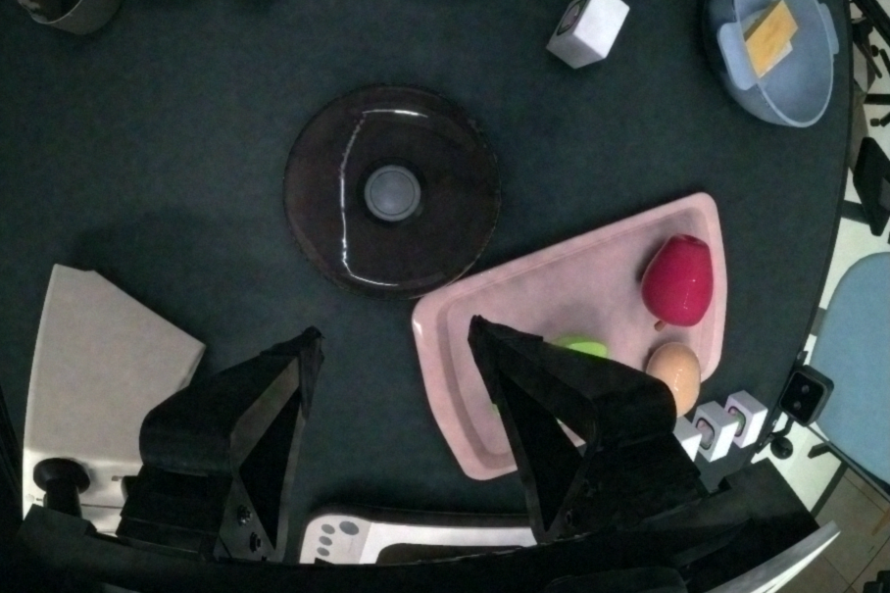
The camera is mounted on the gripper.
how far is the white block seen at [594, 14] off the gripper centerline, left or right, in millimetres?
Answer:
right: 100 millimetres
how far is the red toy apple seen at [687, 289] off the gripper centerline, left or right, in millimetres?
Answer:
right: 159 millimetres
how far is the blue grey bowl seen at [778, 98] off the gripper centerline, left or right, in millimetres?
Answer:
right: 282 millimetres
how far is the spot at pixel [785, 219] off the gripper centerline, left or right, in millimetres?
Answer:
right: 322 millimetres
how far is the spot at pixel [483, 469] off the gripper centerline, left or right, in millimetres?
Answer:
right: 62 millimetres
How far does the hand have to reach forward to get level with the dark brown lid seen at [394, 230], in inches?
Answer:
2.9 inches
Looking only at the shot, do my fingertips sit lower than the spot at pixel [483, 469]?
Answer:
no
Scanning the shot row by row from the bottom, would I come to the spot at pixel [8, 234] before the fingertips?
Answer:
no
